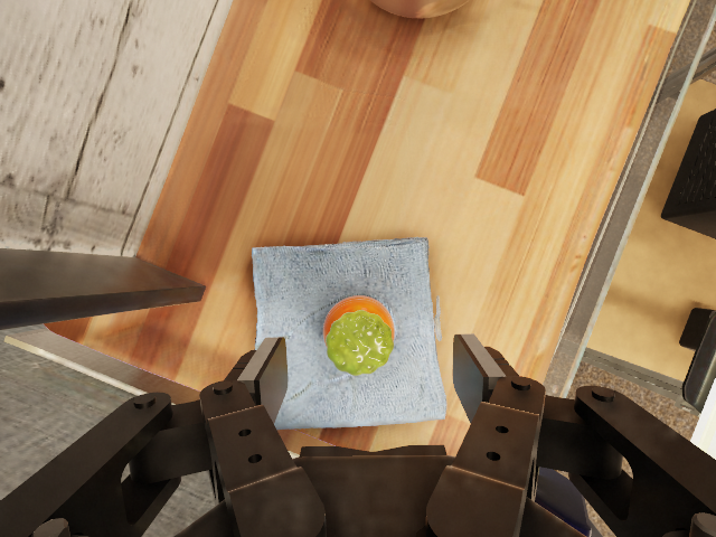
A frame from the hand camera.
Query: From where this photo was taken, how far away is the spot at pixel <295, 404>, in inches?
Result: Approx. 8.7 inches
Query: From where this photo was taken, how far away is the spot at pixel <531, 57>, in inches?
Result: Approx. 9.0 inches
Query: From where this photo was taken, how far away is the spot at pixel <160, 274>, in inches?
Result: Approx. 8.4 inches
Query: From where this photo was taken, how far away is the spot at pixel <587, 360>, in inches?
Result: Approx. 20.7 inches
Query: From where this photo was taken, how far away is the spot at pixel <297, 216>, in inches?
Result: Approx. 9.1 inches
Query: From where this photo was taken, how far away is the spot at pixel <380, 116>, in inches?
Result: Approx. 9.1 inches
